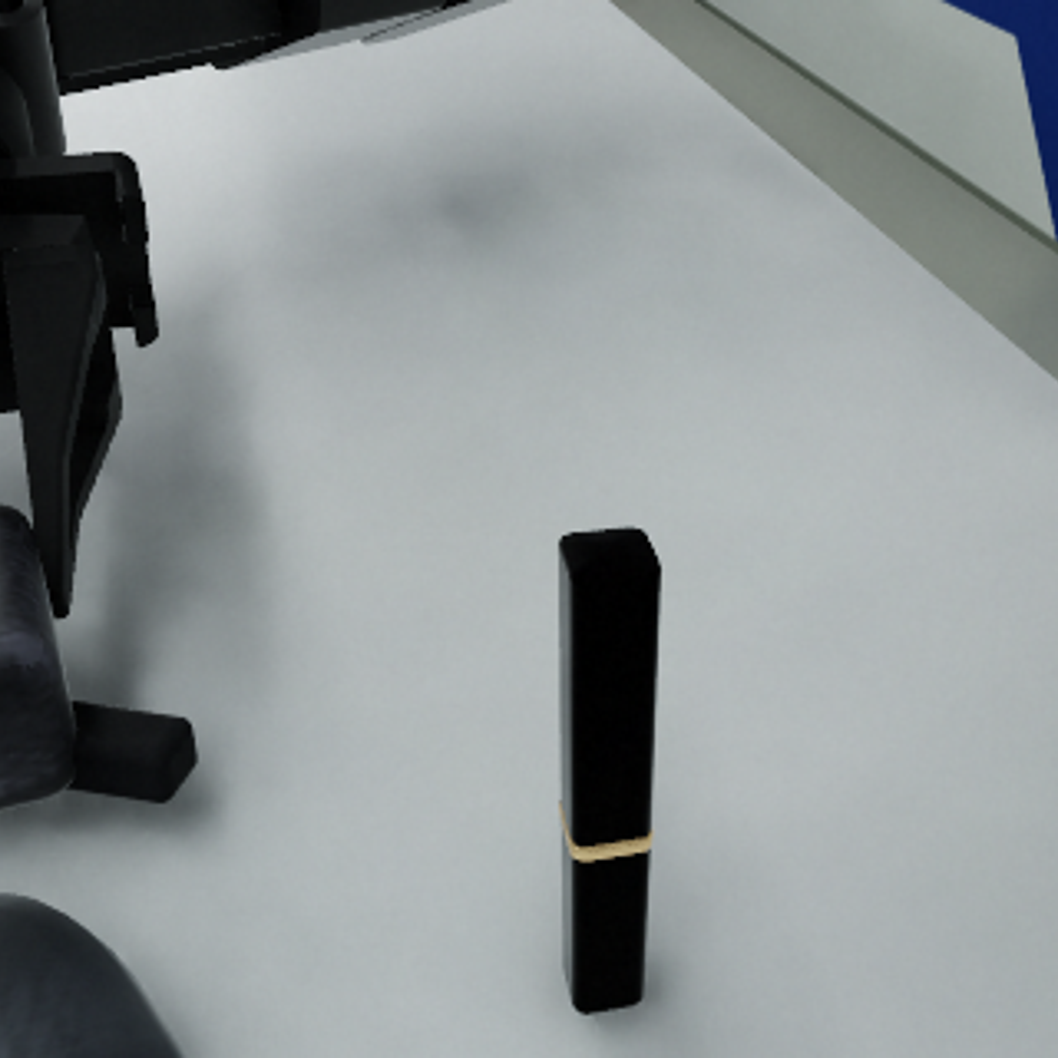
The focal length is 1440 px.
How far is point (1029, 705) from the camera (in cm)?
35.5
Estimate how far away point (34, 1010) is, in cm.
23.6
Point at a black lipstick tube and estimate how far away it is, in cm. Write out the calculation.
Pixel: (596, 629)
Edges: (558, 686), (657, 686)
Span in pixels = 657 - 558 = 99 px
Real span ≈ 1.6 cm
Depth = focal length · real span / span in pixels = 1440 · 1.6 / 99 = 23.3 cm
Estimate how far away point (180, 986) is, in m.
0.271
